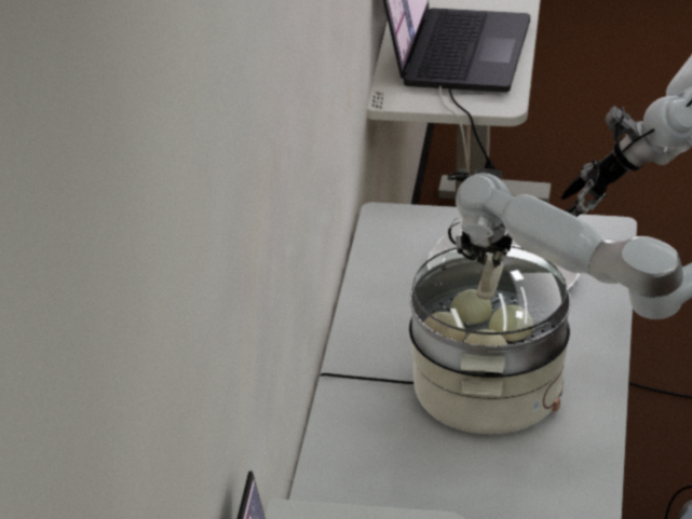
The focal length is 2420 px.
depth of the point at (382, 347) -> 4.76 metres
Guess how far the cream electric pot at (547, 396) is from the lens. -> 4.53 metres
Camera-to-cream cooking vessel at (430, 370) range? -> 4.50 metres
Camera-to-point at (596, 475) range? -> 4.43 metres
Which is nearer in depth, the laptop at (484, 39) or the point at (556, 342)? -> the point at (556, 342)
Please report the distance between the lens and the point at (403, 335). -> 4.80 metres
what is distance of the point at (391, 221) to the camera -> 5.14 metres
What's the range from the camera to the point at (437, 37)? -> 5.47 metres
